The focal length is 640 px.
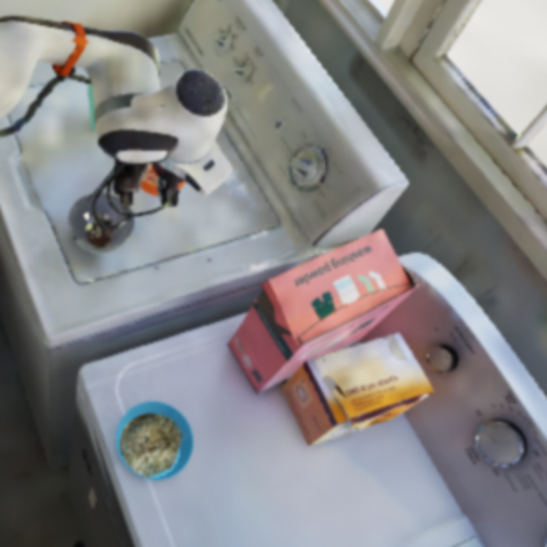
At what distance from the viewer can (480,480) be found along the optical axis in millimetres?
1095

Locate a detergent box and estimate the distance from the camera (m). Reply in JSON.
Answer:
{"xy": [297, 322], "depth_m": 0.931}

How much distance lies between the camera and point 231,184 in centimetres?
132.3

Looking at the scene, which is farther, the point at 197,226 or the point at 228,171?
the point at 197,226

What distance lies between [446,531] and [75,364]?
26.89 inches

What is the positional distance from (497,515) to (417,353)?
0.265 m

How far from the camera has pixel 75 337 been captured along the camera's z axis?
1077 mm

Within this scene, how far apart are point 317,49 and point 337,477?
1.035 metres

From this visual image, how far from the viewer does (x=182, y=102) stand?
0.799 m

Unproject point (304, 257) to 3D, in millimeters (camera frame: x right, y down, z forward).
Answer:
(51, -35, 1280)

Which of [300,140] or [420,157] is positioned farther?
[420,157]

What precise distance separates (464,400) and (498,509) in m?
0.165

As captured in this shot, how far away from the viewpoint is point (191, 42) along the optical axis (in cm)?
147.3

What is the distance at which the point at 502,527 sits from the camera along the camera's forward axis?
1.076 m

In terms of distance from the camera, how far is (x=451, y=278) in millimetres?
1159

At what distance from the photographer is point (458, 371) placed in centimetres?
111.3

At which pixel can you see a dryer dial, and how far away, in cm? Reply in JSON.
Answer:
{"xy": [507, 446], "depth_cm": 105.3}

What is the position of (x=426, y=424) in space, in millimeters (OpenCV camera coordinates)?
(242, 248, 1147)

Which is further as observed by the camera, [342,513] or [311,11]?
[311,11]
